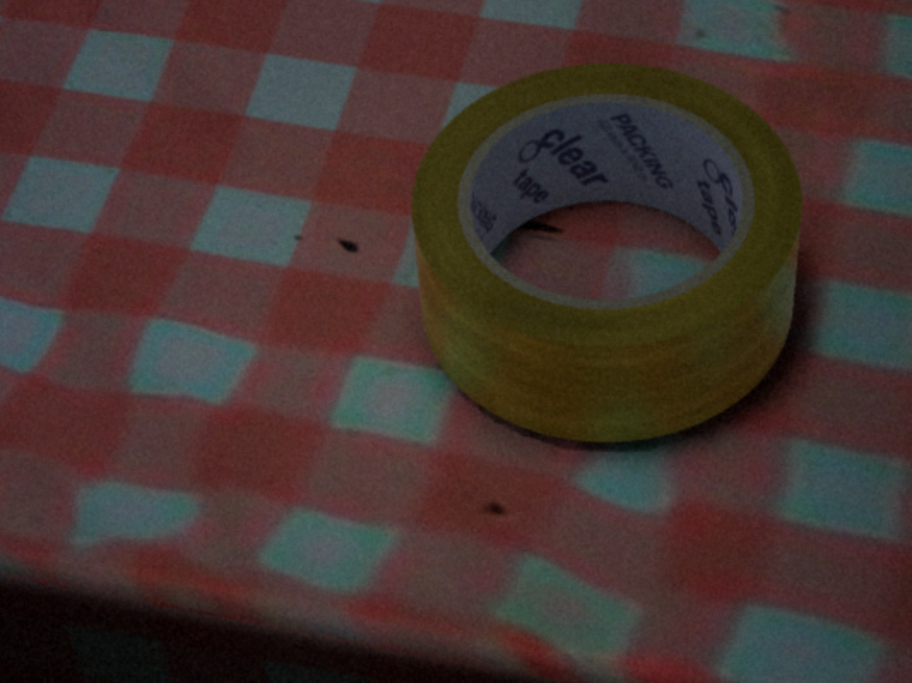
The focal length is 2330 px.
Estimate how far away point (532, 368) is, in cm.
63.6
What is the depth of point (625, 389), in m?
0.635
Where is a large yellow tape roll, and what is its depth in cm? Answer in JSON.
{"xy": [618, 358], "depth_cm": 62.4}
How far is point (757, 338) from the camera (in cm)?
64.4
